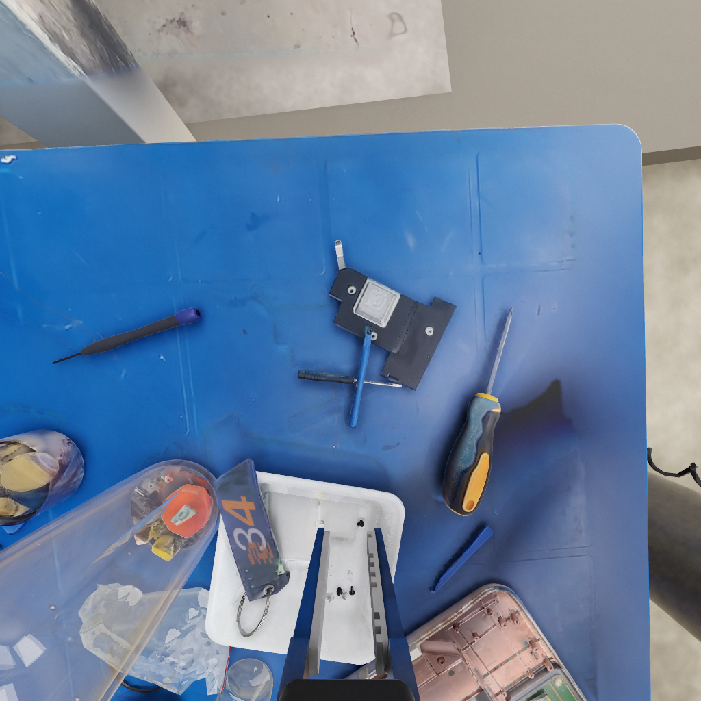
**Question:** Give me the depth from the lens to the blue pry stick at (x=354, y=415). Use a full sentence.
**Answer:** Measured from the camera, the blue pry stick at (x=354, y=415) is 0.172 metres away.

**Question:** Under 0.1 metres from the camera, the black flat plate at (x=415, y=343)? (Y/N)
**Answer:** N

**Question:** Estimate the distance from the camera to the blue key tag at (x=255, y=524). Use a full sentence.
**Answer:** The camera depth at the blue key tag at (x=255, y=524) is 0.161 metres.

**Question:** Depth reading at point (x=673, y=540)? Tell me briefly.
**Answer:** The camera sees point (x=673, y=540) at a depth of 0.265 metres.

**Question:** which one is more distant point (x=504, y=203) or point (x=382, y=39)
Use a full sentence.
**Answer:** Seen from the camera, of point (x=504, y=203) and point (x=382, y=39) the further one is point (x=382, y=39).

